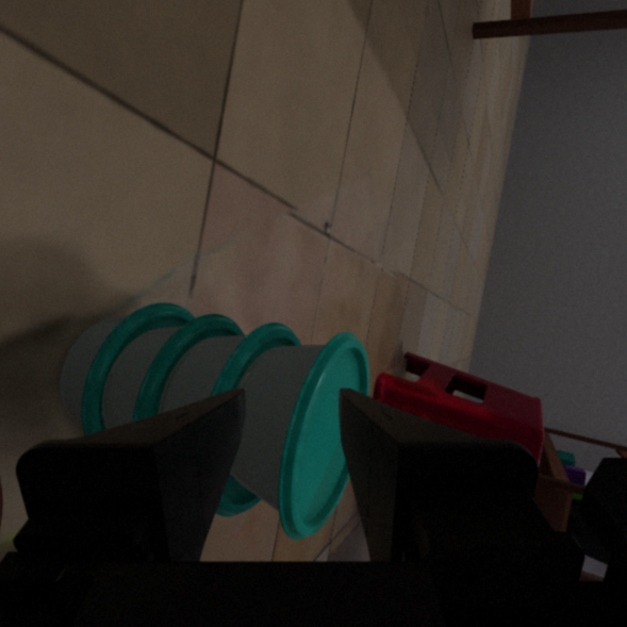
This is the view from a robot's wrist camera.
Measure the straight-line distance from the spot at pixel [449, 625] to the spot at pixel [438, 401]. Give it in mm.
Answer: 1236 millimetres
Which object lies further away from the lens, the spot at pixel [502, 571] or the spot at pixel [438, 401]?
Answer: the spot at pixel [438, 401]
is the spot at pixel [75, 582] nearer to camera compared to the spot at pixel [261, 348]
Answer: yes
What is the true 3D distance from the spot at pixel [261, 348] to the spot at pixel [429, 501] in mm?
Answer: 247 millimetres
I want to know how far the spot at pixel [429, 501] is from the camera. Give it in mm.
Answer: 89 millimetres
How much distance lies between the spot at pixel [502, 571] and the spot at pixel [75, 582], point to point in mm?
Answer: 73 millimetres
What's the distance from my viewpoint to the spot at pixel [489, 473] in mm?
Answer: 93 millimetres
